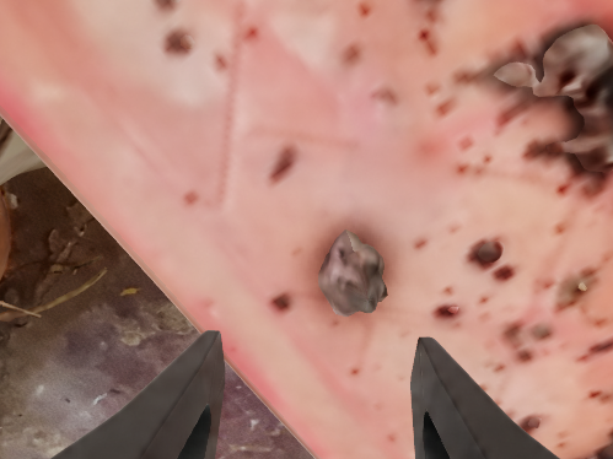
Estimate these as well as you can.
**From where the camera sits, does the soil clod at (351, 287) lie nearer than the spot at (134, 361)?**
Yes.

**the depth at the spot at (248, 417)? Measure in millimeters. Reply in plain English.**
The spot at (248, 417) lies at roughly 1076 millimeters from the camera.

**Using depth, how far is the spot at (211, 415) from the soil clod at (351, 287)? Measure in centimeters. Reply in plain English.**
The straight-line distance between the spot at (211, 415) and the soil clod at (351, 287) is 5.3 centimeters.

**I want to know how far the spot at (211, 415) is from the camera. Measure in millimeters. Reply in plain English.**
The spot at (211, 415) sits 96 millimeters from the camera.

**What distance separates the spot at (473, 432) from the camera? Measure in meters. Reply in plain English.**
The distance between the lens and the spot at (473, 432) is 0.068 meters.

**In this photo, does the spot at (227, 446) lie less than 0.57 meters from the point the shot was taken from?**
No.

